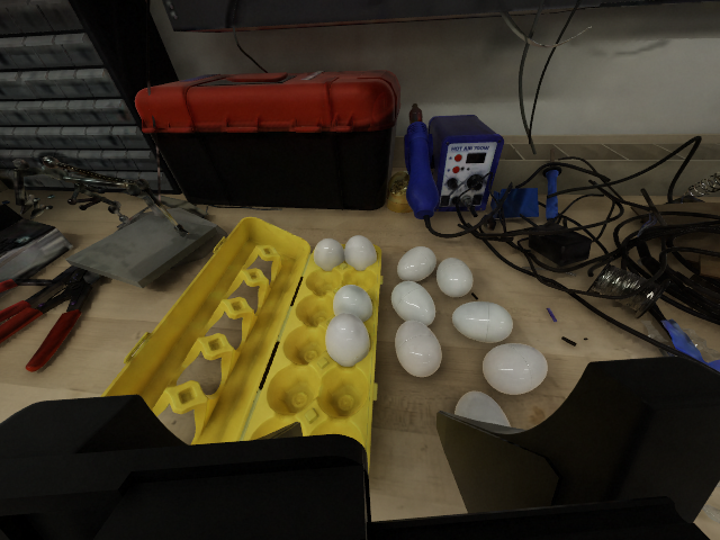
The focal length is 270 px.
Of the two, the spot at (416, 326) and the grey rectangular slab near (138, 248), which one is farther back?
grey rectangular slab near (138, 248)

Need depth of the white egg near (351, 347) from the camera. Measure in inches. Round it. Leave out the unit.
10

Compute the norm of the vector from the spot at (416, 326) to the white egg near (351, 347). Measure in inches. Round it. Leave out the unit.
3

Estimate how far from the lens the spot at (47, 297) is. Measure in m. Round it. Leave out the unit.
0.40

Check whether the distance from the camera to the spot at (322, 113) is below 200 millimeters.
No

